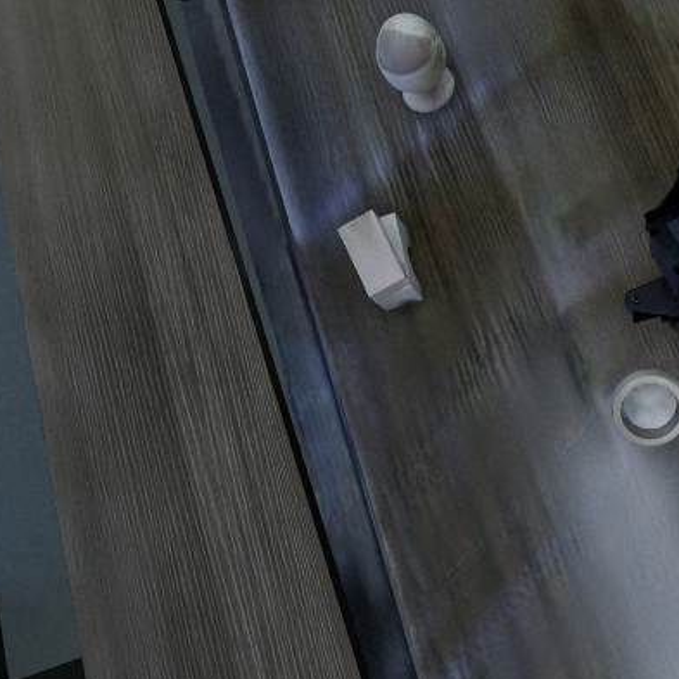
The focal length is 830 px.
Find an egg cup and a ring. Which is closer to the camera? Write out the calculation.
Egg cup: pixel (434, 92), depth ≈ 63.5 cm
Ring: pixel (671, 384), depth ≈ 45.1 cm
Compare the depths: 45.1 < 63.5
Closer to the camera: ring
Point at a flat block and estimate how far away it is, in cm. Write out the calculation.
Position in the image: (363, 249)
Edges: (355, 219), (392, 293)
Size in pixels = √((392 - 355)² + (293 - 219)²) = 83 px
True size ≈ 6.0 cm
Distance = focal length · true size / size in pixels = 830 · 6.0 / 83 = 60.0 cm
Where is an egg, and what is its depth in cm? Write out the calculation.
Position in the image: (401, 31)
Edges: (377, 43), (435, 43)
Size in pixels = 435 - 377 = 58 px
True size ≈ 4.1 cm
Distance = focal length · true size / size in pixels = 830 · 4.1 / 58 = 58.7 cm
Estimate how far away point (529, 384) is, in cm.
57.5
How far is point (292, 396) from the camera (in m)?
0.61
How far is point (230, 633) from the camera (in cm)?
45.1
